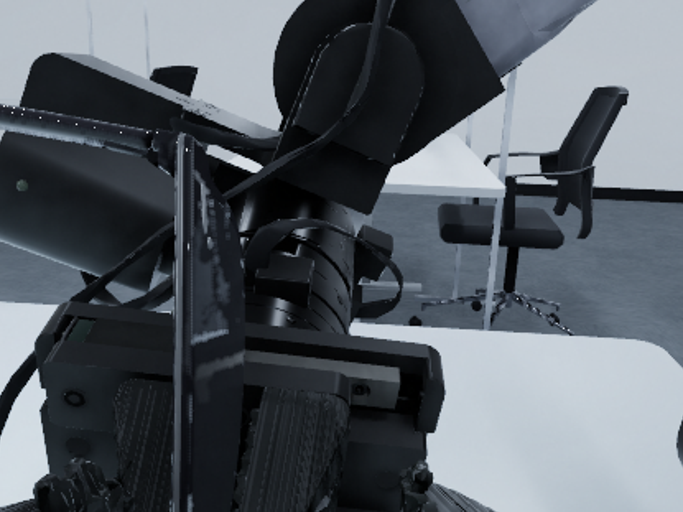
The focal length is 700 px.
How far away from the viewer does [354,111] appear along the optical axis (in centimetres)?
20.5

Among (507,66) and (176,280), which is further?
(507,66)

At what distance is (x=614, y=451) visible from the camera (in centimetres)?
54.4

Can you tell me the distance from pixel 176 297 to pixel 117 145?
0.023m

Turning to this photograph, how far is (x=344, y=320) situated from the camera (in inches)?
8.56

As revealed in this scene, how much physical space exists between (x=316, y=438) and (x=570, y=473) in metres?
0.422

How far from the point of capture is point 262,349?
0.177m

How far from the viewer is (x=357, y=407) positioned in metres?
0.186

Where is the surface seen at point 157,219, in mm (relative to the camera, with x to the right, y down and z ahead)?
(-61, -12, 232)

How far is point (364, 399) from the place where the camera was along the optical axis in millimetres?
177

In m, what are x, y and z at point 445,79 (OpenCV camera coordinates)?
(0.033, -0.055, 0.222)

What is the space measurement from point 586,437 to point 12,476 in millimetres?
442

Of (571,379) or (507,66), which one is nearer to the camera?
(507,66)

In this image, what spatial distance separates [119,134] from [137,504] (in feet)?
0.261

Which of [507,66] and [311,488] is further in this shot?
[507,66]

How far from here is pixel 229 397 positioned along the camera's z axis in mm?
110

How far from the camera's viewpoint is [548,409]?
24.11 inches

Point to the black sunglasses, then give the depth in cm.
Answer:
[198,333], 8.9 cm
